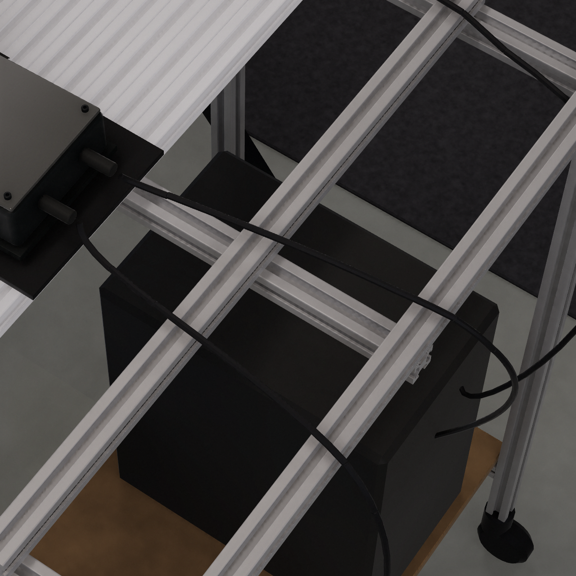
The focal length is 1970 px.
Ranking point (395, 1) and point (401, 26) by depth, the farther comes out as point (401, 26).
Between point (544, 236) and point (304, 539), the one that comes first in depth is point (304, 539).
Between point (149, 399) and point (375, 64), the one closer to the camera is point (149, 399).
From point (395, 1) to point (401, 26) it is 0.87 m.
